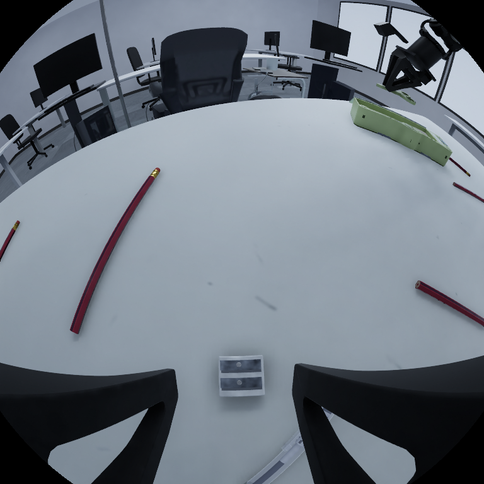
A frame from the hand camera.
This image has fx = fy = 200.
The red pencil at pixel (137,198) closer than 9 centimetres to the fingertips? Write 1 for yes and 0 for no. 0
How would you describe where the spot at pixel (132,212) is, relative to the fingers, on all three gripper axes? A rough figure will do. Use a full sentence. Along the gripper's own axes, the spot at pixel (132,212) is offset from the fingertips by 10 centimetres to the left, 9 centimetres up and 11 centimetres forward.
Is the silver pencil sharpener beyond where the jaws end up after a 6.8 centimetres advance along their pointing direction? Write 1 for yes and 0 for no. 0
I'm the arm. In my wrist camera, how far is the spot at pixel (117,228) above or below where I'm pointing? A rough figure will do. Use a full sentence. To line the gripper up with the spot at pixel (117,228) in its own frame, it must move 8 centimetres up.
Fingertips to the spot at pixel (258,367): how far? A rough figure will do. Use a full sentence. From the fingertips, the distance to the spot at pixel (258,367) comes to 4 centimetres.
how far away is the spot at pixel (117,228) from the camera in this shot
A rough figure will do. Use a full sentence. In this image, the depth of the spot at pixel (117,228) is roughly 16 centimetres.
Is the spot at pixel (117,228) positioned to the left or right of the gripper in this frame? Use a full sentence. In the photo, the spot at pixel (117,228) is found to the left of the gripper.
Within 3.2 centimetres, is the end effector aimed at the silver pencil sharpener? Write 1 for yes and 0 for no. 1
